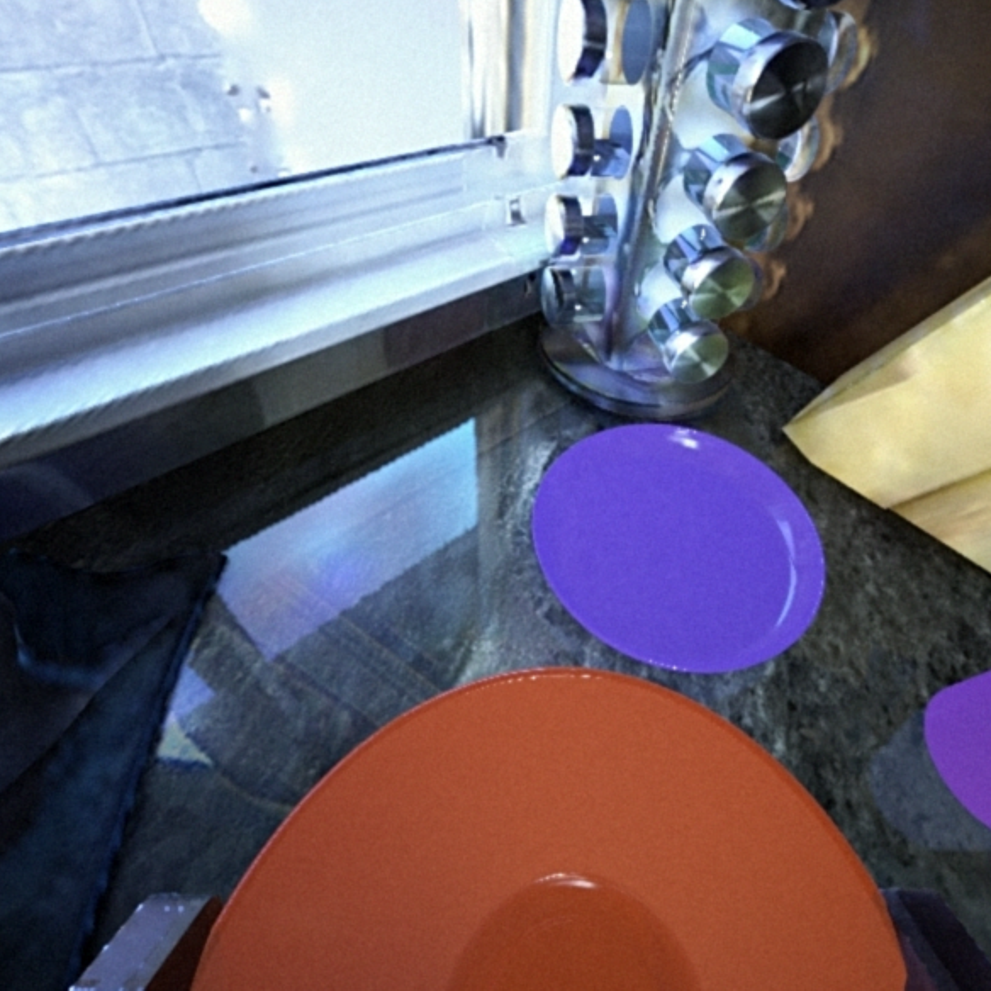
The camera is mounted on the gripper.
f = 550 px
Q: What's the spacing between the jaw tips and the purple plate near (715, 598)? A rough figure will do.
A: About 11 inches.
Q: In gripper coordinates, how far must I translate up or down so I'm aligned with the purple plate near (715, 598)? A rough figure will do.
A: Down 2 inches.
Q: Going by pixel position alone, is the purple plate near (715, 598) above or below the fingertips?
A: Above.
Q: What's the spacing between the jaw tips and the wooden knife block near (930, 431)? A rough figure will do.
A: About 15 inches.
